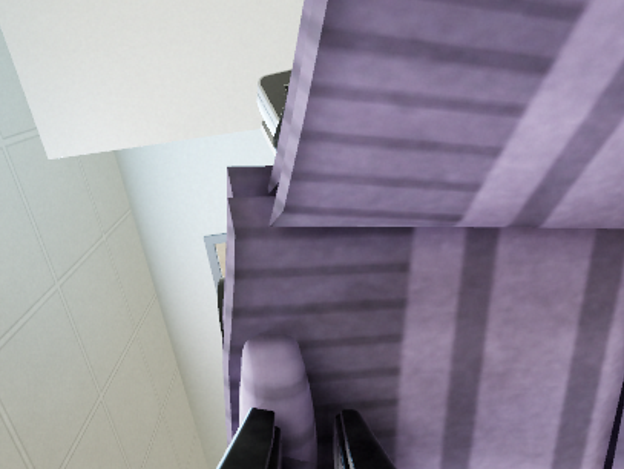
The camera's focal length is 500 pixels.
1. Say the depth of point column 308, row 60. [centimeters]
6cm.
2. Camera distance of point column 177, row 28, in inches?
55in.
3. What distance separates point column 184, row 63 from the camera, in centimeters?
143cm.
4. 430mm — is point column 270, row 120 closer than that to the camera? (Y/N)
Y.
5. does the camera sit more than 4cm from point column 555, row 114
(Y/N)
Y.
